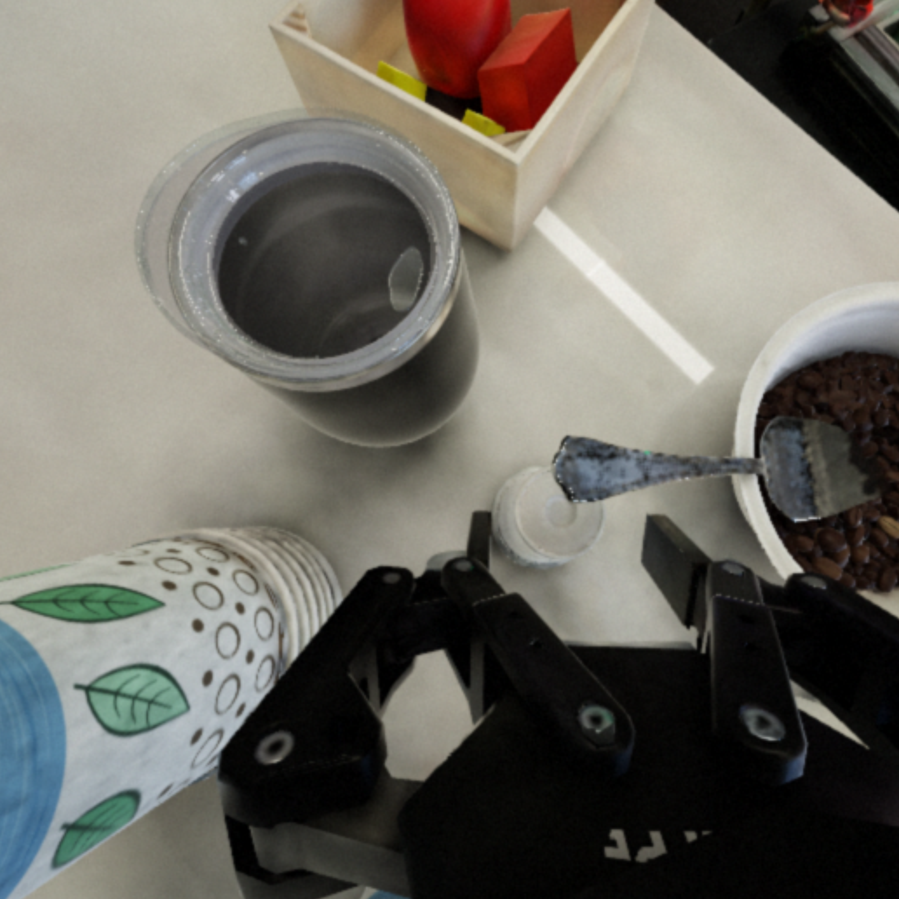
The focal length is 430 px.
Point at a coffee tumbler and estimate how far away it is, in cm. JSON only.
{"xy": [338, 258], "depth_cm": 12.4}
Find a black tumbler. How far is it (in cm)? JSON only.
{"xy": [415, 394], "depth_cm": 14.1}
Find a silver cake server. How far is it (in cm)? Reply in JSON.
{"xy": [586, 467], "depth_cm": 12.1}
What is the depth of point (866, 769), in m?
0.067
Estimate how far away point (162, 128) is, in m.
0.254
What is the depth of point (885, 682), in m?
0.091
